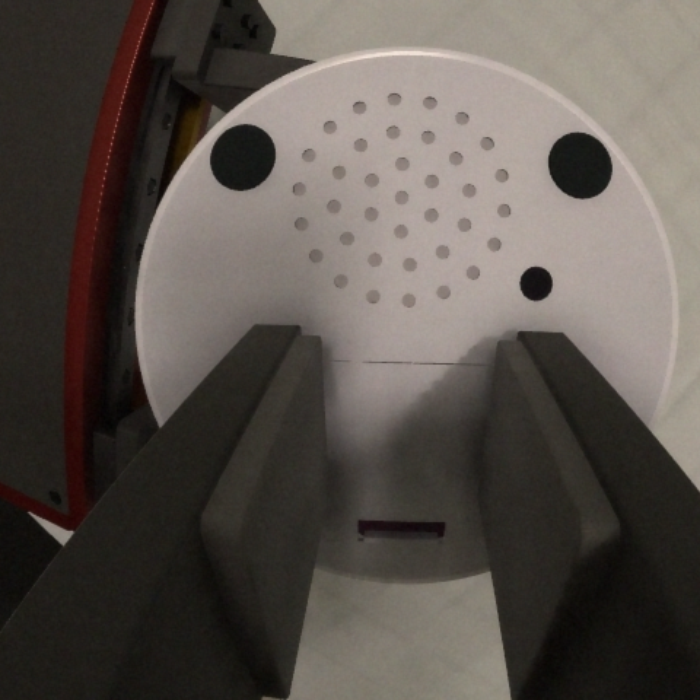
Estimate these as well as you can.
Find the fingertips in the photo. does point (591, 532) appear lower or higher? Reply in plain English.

In the photo, point (591, 532) appears lower than the fingertips.

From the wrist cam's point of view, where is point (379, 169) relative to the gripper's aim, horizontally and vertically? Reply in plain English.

For a straight-on approach to point (379, 169), shift the end effector 4 mm to the left and 34 mm up.

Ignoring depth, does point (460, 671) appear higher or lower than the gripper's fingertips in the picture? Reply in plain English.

In the picture, point (460, 671) appears lower than the gripper's fingertips.

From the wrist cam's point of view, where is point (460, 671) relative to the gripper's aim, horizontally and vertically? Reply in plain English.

For a straight-on approach to point (460, 671), shift the end effector 40 mm to the right and 253 mm down.

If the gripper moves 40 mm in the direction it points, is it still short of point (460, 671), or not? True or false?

true

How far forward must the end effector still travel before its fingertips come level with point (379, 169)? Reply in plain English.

The approach-axis offset between the TCP and point (379, 169) is 8 mm.

